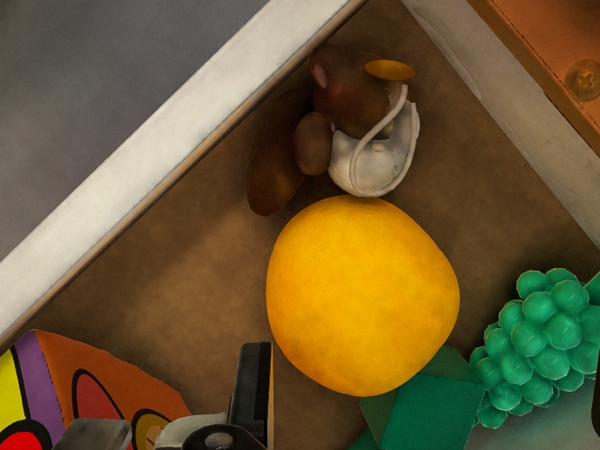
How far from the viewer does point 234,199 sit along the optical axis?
24.1 cm

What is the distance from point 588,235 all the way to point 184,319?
148mm

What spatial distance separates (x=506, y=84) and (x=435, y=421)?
116mm

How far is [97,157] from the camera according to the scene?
72.2cm

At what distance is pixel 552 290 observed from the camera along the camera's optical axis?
0.240 meters

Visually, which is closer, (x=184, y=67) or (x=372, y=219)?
(x=372, y=219)

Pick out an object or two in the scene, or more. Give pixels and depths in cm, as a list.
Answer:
- yellow toy ball (368,254): 19.7 cm
- brown toy (372,90): 19.8 cm
- green grapes (557,327): 23.2 cm

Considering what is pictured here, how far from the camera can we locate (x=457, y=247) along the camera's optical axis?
259mm

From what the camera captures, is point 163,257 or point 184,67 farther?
point 184,67

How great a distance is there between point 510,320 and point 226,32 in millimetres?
534

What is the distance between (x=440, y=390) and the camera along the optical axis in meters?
0.239

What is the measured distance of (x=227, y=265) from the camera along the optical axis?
24.8cm

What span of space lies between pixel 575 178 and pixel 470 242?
55 mm

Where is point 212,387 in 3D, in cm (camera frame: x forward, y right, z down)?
(26.0, -3.2, 6.0)

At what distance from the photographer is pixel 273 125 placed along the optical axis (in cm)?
21.4

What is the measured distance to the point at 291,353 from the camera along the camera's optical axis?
21.0 centimetres

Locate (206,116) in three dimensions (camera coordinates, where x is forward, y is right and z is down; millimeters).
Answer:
(164, -22, -25)

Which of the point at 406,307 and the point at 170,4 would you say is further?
the point at 170,4
